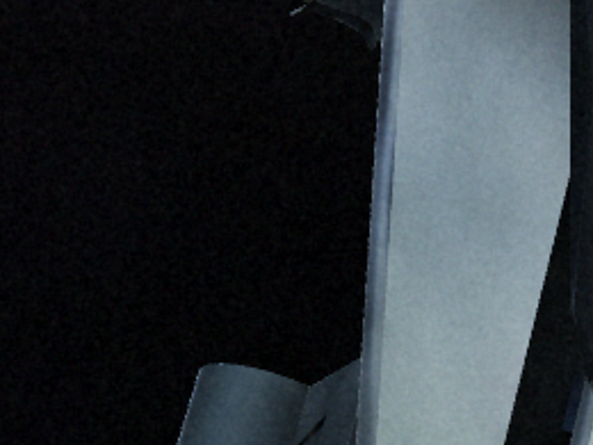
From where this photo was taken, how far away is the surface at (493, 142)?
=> 296 millimetres
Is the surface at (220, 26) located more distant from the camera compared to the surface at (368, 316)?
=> Yes
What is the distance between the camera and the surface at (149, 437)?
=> 721 millimetres
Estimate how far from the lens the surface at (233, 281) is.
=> 711 millimetres
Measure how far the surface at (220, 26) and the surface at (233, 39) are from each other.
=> 3 millimetres
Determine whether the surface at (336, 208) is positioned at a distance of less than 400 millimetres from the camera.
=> No
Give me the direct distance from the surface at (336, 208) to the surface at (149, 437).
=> 53 millimetres
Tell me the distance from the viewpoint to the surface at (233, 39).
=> 694 millimetres
